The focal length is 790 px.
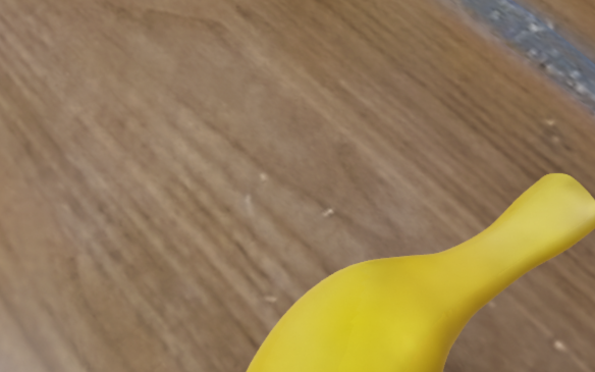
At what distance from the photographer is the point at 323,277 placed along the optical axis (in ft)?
0.714

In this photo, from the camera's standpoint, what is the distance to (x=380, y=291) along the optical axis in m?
0.125

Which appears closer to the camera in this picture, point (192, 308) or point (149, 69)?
point (192, 308)

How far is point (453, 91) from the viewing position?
0.822 ft

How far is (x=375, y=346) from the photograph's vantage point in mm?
118

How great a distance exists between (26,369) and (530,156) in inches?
6.08

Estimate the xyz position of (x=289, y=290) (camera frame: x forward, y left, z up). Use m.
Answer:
(0.216, 0.002, -0.029)

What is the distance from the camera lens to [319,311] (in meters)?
0.124

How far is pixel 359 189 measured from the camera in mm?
232

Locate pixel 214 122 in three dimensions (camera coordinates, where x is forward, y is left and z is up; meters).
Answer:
(0.244, 0.025, 0.019)

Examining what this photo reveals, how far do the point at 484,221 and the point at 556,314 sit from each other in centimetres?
3.3

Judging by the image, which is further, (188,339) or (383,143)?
(383,143)

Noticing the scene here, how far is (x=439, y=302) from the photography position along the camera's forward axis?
0.129 meters

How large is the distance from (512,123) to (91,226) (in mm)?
130

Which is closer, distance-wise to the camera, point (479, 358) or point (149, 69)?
point (479, 358)

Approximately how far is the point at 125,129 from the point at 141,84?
0.018 meters

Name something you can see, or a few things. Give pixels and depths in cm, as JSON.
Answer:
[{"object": "yellow toy banana", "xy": [355, 318], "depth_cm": 12.2}]

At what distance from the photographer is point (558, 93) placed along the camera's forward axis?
25.0 centimetres
